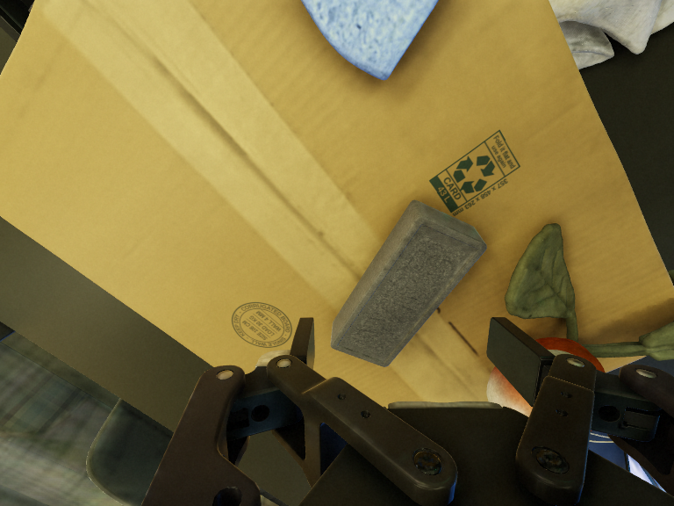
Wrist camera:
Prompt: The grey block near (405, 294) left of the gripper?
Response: No.

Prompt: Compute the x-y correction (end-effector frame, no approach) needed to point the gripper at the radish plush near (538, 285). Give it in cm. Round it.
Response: 11 cm to the right; 0 cm up.

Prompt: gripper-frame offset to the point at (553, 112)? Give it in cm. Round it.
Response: 9 cm to the right; 11 cm up; 4 cm forward.

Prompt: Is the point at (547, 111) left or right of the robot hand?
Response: Right.

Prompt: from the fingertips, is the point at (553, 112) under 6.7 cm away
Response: No.

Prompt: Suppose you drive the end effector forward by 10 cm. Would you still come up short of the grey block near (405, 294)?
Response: No.

